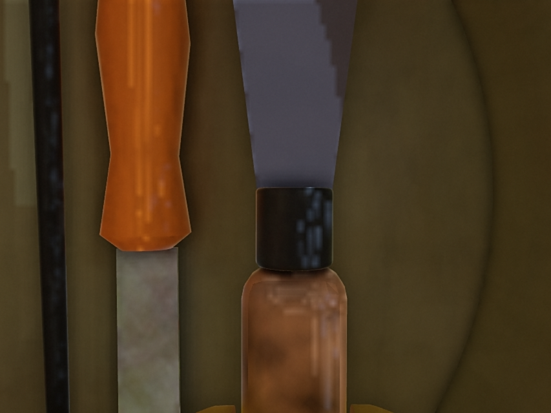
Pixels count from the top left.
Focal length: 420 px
- If I'm looking through this camera, how far away is the utensil near 292,72?
- 8.3 centimetres
- If I'm looking through this camera, how far away is the black chopstick near 50,127?
- 9.8 centimetres
- If I'm looking through this camera, how far away is the orange knife near 153,48?
- 10.1 centimetres
- If I'm looking through this camera, how far away is the point at 371,163?
- 11.7 centimetres
- If I'm looking through this camera, how far away is the point at 408,401?
- 11.6 centimetres
- If I'm looking through this camera, how far away is the point at 393,112?
- 11.7 centimetres
- Check if the point at 26,180 is closer to camera than the point at 298,178.
- No
